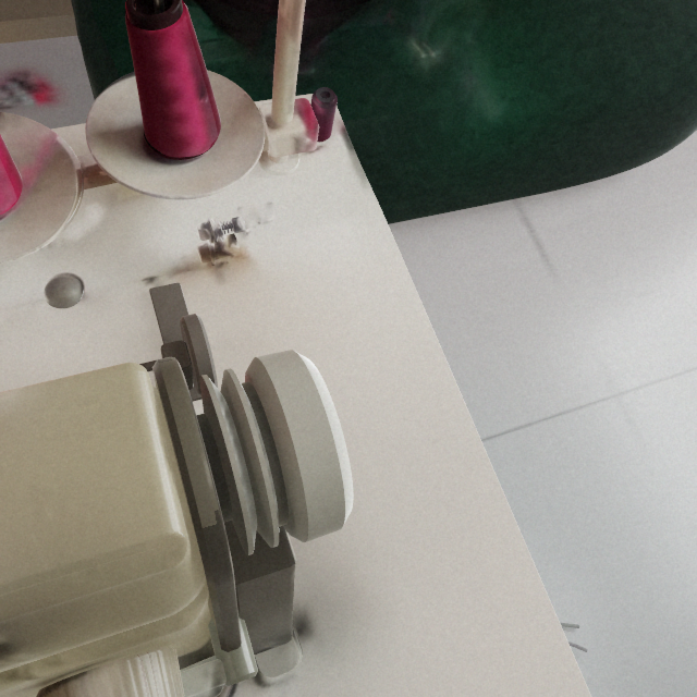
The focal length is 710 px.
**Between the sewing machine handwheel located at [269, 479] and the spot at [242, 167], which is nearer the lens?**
The sewing machine handwheel located at [269, 479].

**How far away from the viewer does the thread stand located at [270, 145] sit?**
Approximately 0.529m.

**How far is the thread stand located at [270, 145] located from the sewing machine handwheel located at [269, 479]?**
Approximately 0.342m.

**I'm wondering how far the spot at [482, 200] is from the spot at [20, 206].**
Approximately 1.139m.

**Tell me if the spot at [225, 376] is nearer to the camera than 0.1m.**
No.

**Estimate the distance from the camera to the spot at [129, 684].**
Approximately 0.271m.

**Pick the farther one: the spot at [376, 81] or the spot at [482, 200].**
The spot at [482, 200].

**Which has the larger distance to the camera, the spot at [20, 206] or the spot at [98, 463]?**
The spot at [20, 206].

